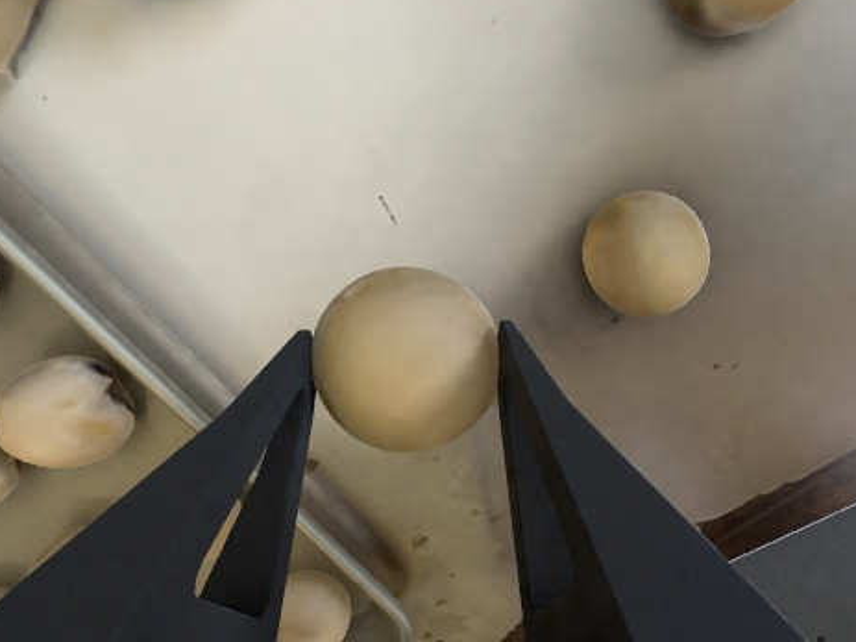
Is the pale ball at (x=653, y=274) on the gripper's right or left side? Right
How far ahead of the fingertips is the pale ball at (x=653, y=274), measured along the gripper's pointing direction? Around 4.5 centimeters
